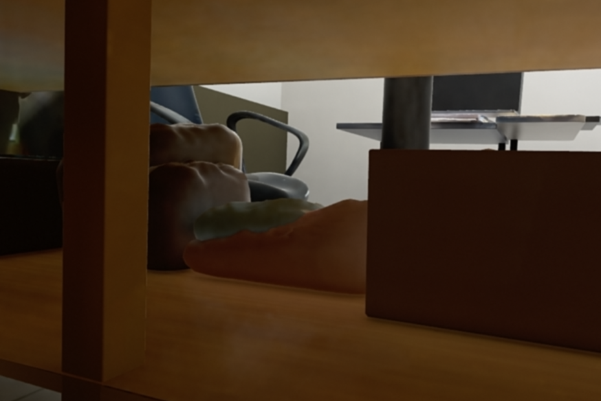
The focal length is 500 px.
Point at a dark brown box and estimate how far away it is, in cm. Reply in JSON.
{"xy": [459, 221], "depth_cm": 58.6}
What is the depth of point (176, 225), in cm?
88.2
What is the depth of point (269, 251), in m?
0.78
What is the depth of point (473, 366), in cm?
49.3
